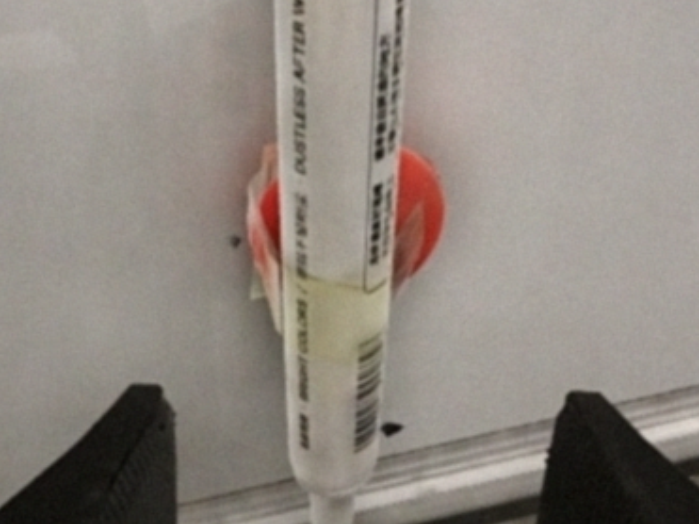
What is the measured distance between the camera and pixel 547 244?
176 millimetres

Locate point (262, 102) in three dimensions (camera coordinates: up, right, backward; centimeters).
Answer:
(2.3, -1.2, -14.8)

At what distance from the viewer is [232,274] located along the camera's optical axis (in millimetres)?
168

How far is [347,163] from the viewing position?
12.1 cm

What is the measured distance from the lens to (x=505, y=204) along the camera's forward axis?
168 millimetres

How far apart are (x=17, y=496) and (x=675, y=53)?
0.112 metres

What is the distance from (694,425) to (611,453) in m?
0.116

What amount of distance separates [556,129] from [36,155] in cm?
7.8

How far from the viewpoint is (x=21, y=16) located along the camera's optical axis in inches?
5.23

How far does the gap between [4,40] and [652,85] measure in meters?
0.095

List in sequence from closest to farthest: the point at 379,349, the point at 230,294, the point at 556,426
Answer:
the point at 556,426 → the point at 379,349 → the point at 230,294

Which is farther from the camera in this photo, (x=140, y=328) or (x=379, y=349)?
(x=140, y=328)

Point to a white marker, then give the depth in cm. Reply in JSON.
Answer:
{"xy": [341, 142], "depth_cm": 11.9}

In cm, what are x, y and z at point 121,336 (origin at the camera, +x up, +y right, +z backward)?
(-1.2, -3.8, -17.2)

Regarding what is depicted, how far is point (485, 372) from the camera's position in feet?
0.638

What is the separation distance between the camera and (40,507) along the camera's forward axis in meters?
0.095

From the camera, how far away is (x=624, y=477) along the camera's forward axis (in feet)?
0.331

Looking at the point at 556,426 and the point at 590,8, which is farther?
the point at 590,8
